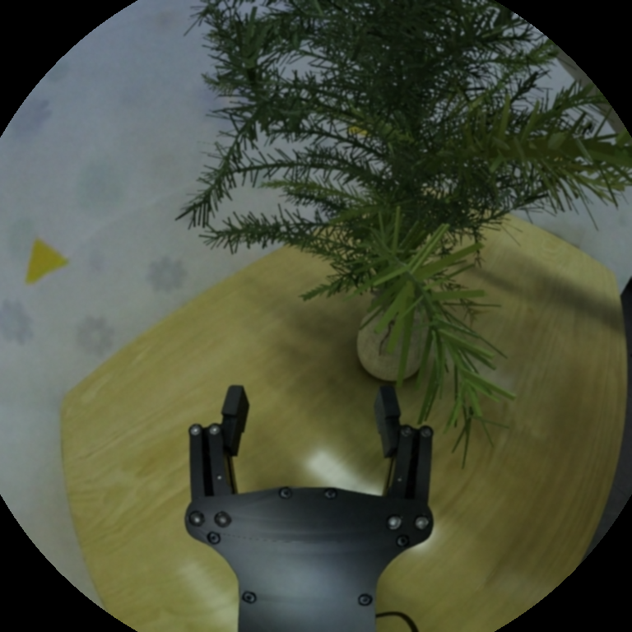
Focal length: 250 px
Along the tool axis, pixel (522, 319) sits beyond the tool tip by one hundred twenty-four millimetres.
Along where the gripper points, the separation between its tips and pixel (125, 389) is seventy-seven millimetres.
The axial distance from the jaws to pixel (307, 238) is ninety-eight millimetres.
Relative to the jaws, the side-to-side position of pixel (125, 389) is two hundred fifty-four millimetres left.
